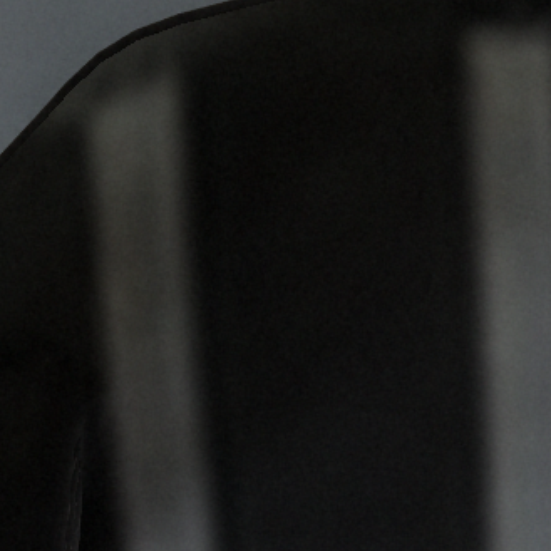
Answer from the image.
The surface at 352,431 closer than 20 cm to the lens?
yep
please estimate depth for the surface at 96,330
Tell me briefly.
The surface at 96,330 appears at a camera distance of 9.5 cm.
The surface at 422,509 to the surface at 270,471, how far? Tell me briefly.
The surface at 422,509 and the surface at 270,471 are 1.0 cm apart.
